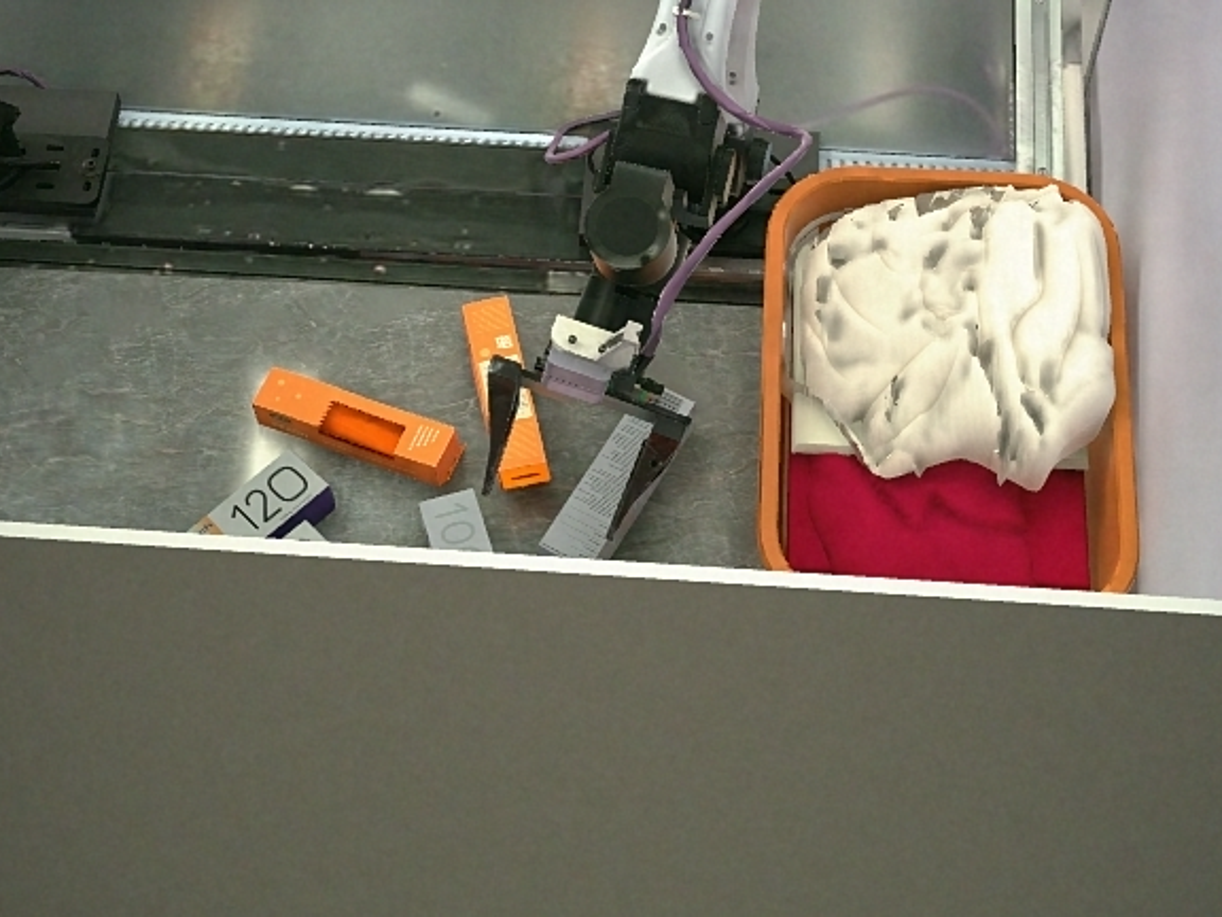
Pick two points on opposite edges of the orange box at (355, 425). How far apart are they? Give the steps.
Real size ≈ 16.6 cm
Opposite edges: (258, 392), (458, 461)
Size in the image = √((458 - 258)² + (461 - 392)²) = 212 px
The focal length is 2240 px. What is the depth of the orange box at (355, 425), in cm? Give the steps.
Depth = focal length × real size / size in the image = 2240 × 16.6 / 212 = 175.4 cm
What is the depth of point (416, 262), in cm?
188.4
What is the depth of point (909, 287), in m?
1.658
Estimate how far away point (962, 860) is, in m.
0.876
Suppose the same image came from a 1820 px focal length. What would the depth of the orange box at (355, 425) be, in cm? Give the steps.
Depth = focal length × real size / size in the image = 1820 × 16.6 / 212 = 142.5 cm
